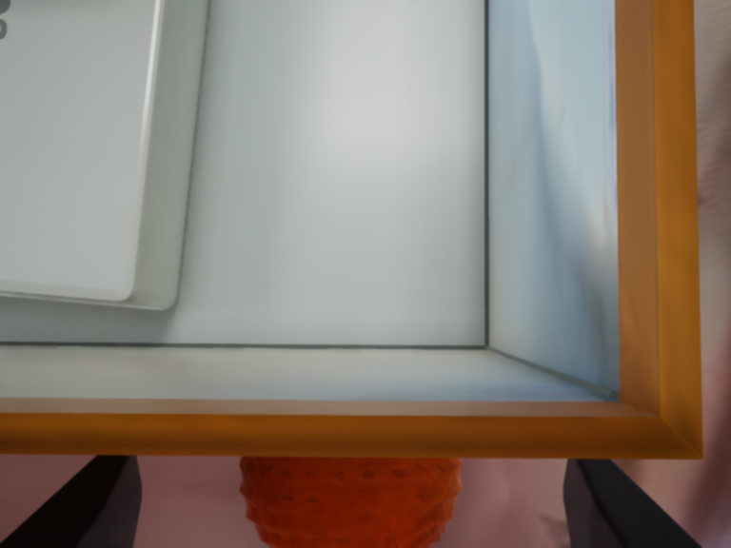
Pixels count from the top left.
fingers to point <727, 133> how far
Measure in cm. 11.1
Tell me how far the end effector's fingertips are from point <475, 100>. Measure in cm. 8.6
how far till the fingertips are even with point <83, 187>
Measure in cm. 3.7
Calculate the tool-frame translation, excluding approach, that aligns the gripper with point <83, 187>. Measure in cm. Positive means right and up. [-4.7, 3.1]
